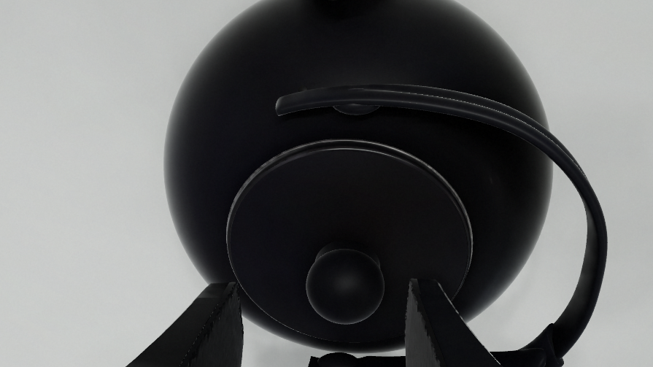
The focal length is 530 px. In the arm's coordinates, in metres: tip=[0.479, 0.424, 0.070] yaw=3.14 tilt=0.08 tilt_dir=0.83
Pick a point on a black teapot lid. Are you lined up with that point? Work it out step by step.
Black teapot lid: pixel (319, 244)
Going straight down, the gripper lands at: (328, 292)
Offset right in the picture ≈ -0.004 m
Offset up in the picture ≈ 0.003 m
Picture right, in the arm's axes = (cos(yaw), sin(yaw)) = (cos(3.14), sin(3.14)) = (-1.000, 0.002)
Picture up, in the arm's axes = (-sin(yaw), cos(yaw)) = (-0.002, -1.000)
Move = offset right × picture right + offset up × picture up = -0.004 × (-1.000, 0.002) + 0.003 × (-0.002, -1.000) = (0.004, -0.003) m
New position = tip + move = (0.479, 0.424) + (0.004, -0.003) = (0.483, 0.421) m
Distance to move = √(0.004² + (-0.003)²) = 0.005 m
Lined up (within 0.02 m)? 0.005 < 0.02, so yes
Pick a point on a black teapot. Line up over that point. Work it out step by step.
Black teapot: pixel (315, 47)
Going straight down, the gripper lands at: (328, 292)
Offset right in the picture ≈ -0.005 m
Offset up in the picture ≈ 0.052 m
Picture right, in the arm's axes = (cos(yaw), sin(yaw)) = (cos(3.14), sin(3.14)) = (-1.000, 0.002)
Picture up, in the arm's axes = (-sin(yaw), cos(yaw)) = (-0.002, -1.000)
Move = offset right × picture right + offset up × picture up = -0.005 × (-1.000, 0.002) + 0.052 × (-0.002, -1.000) = (0.005, -0.052) m
New position = tip + move = (0.479, 0.424) + (0.005, -0.052) = (0.484, 0.372) m
Distance to move = √(0.005² + (-0.052)²) = 0.052 m
Already lined up (within 0.02 m)? 0.052 ≥ 0.02, so no
